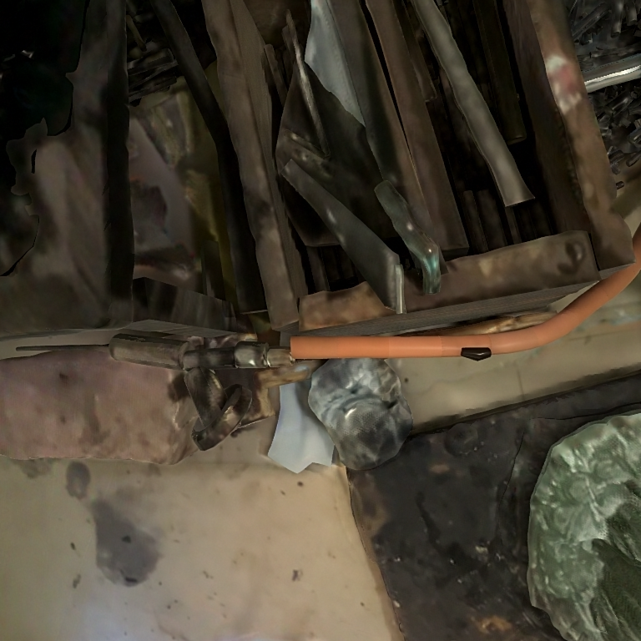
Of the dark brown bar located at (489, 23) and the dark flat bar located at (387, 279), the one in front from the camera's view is the dark flat bar.
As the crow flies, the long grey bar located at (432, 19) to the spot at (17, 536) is 68.4 cm.
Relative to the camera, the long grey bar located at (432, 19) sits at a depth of 36.5 cm.
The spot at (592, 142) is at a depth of 31.9 cm.
